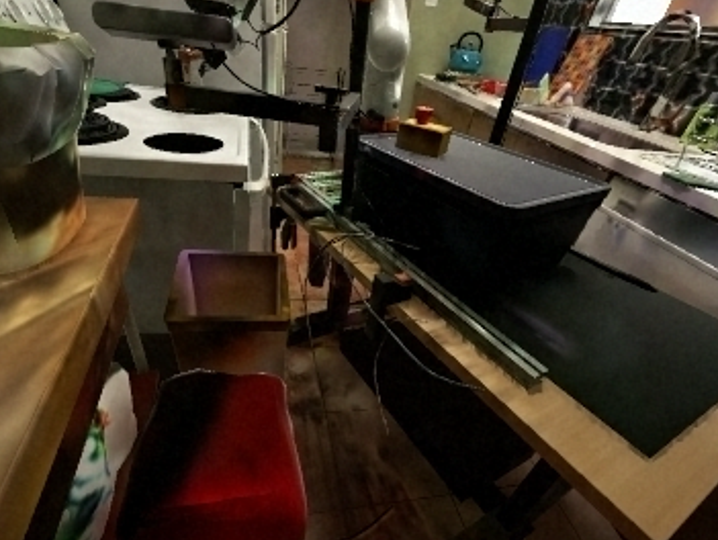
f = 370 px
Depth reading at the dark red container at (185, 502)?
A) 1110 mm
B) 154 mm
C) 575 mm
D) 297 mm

D

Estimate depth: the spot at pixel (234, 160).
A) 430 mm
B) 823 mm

B

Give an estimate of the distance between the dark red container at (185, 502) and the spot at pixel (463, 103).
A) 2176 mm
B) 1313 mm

A

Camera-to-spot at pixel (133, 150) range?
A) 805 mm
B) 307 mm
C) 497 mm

A

